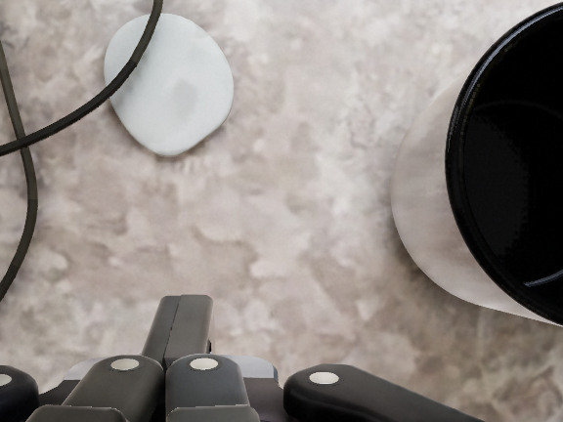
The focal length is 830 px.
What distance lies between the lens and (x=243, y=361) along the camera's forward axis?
14.4cm

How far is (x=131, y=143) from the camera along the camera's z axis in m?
0.291

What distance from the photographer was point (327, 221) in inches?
11.45

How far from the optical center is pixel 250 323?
289mm

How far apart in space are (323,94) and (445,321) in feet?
0.295

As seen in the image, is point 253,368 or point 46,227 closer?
point 253,368

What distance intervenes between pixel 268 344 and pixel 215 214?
4.9cm

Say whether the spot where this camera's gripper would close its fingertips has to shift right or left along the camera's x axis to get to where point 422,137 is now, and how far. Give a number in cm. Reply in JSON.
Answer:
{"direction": "right", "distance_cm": 5.9}

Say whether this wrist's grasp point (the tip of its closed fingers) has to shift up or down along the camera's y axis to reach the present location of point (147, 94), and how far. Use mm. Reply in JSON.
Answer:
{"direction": "up", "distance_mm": 68}

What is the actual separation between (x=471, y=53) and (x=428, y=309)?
0.091 meters

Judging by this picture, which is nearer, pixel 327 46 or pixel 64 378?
pixel 64 378

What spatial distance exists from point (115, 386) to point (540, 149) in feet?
0.674

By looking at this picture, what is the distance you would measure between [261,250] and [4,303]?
0.300 ft

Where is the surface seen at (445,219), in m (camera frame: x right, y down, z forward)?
(0.040, 0.002, 0.207)

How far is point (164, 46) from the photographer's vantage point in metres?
0.288

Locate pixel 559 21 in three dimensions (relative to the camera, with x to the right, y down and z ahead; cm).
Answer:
(6.6, -4.5, 19.9)

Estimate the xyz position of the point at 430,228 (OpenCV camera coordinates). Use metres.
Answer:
(0.041, 0.005, 0.229)

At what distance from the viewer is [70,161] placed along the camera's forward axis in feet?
0.951

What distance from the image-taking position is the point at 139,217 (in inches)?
11.40

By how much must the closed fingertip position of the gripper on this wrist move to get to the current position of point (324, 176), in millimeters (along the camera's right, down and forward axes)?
(34, -40, 116)

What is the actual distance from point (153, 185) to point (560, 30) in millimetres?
144

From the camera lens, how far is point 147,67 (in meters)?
0.288

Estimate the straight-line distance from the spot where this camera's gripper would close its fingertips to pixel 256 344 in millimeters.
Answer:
116

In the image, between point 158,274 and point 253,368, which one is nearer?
point 253,368

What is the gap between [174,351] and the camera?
140 millimetres
